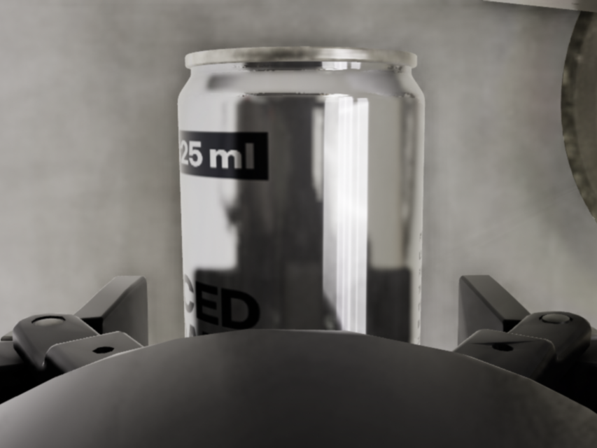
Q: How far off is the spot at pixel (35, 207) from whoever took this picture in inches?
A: 8.3
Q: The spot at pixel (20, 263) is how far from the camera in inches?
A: 8.4
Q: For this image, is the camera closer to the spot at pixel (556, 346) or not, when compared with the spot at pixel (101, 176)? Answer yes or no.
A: Yes
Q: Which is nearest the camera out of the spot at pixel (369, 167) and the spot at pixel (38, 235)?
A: spot at pixel (369, 167)
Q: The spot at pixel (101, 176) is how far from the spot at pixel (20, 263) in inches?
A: 1.5
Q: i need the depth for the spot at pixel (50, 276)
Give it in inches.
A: 8.4
